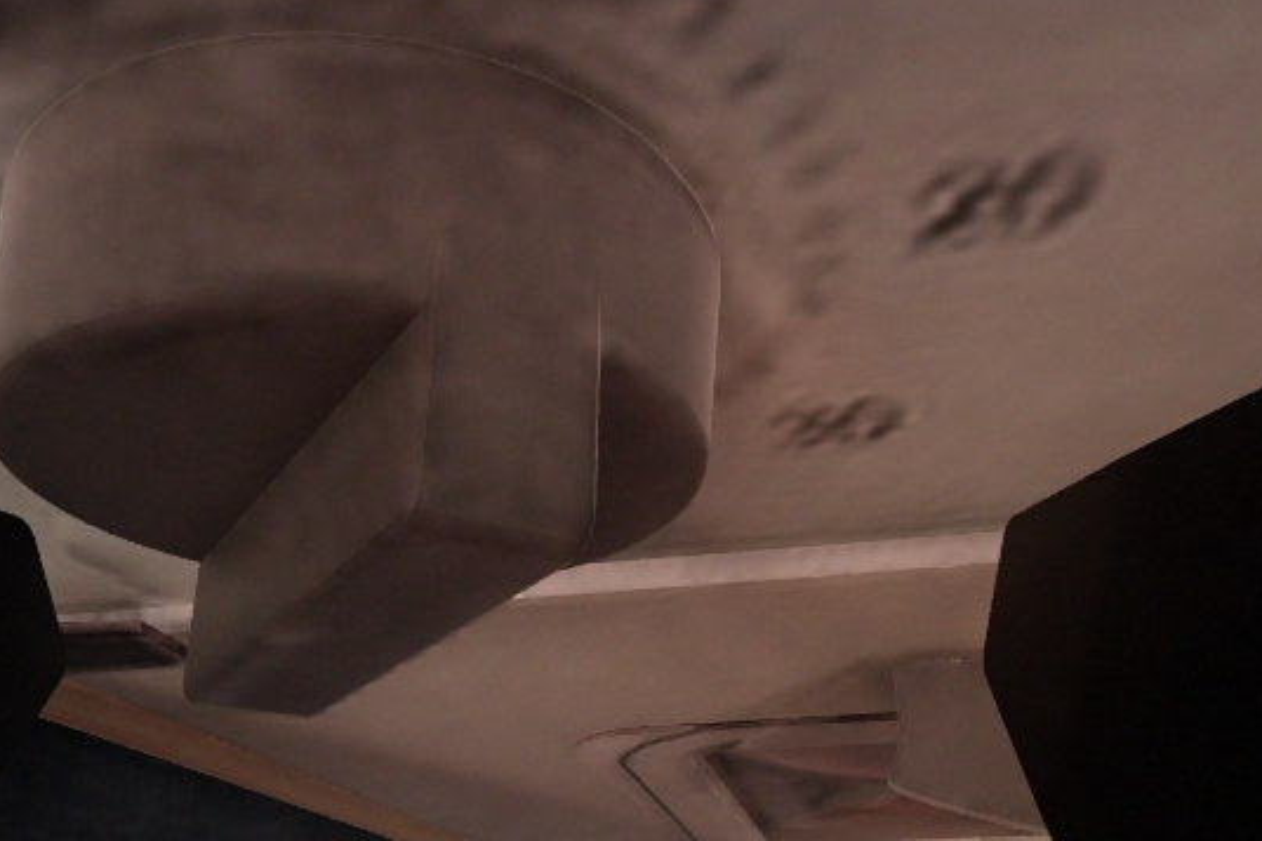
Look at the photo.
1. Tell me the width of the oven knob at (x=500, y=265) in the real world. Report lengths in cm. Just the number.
3.9
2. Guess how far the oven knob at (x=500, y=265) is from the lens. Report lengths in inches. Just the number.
2.1
